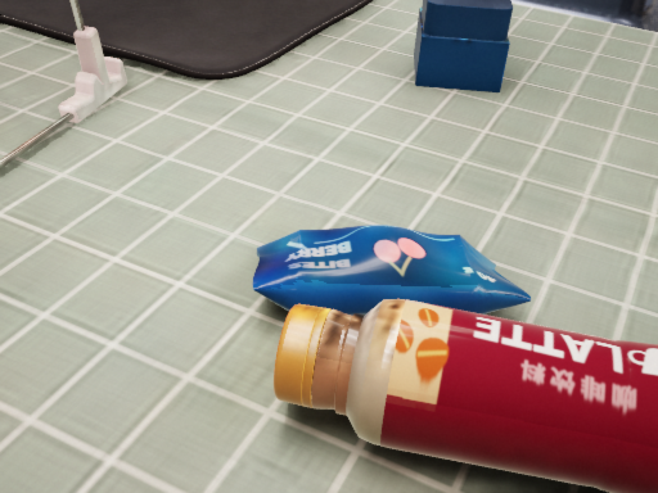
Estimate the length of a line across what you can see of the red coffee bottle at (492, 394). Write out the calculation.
Real size ~ 5.2 cm
Edge pixels: (479, 466), (506, 318)
Size in pixels = sqrt((506 - 479)**2 + (466 - 318)**2) = 150 px
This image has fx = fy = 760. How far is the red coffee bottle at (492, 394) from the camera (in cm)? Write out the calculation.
Depth = focal length * real size / size in pixels = 760 * 5.2 / 150 = 26.3 cm
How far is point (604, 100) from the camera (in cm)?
55.9
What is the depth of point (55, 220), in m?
0.399
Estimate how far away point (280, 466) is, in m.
0.280
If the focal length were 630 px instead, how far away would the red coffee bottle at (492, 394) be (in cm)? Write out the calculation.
Depth = focal length * real size / size in pixels = 630 * 5.2 / 150 = 21.8 cm
